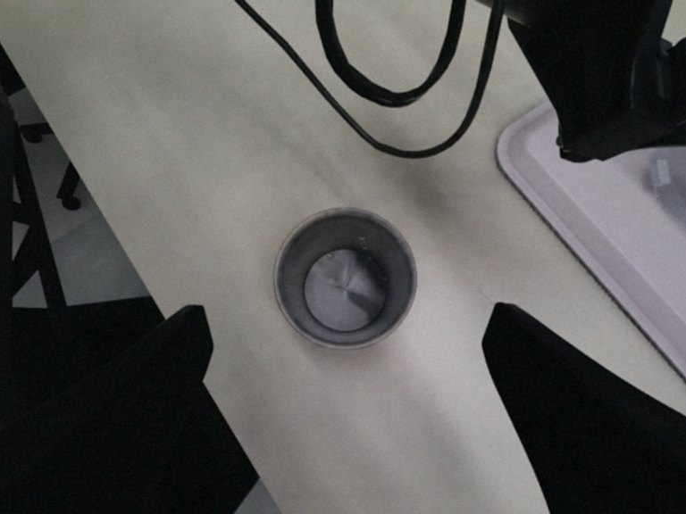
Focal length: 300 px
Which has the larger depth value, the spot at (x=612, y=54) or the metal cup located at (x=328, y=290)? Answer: The metal cup located at (x=328, y=290)
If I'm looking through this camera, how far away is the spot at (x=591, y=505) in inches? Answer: Roughly 2.5 inches
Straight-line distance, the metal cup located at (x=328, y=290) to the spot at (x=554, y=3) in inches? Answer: Roughly 7.1 inches
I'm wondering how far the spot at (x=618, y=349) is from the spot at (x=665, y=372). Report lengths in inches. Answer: Roughly 1.3 inches
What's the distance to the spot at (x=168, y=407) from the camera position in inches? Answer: Roughly 3.2 inches
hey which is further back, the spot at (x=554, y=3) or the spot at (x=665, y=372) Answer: The spot at (x=665, y=372)
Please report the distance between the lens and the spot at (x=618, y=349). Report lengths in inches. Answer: Roughly 8.4 inches
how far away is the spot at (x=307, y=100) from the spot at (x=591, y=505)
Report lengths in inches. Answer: Roughly 11.1 inches
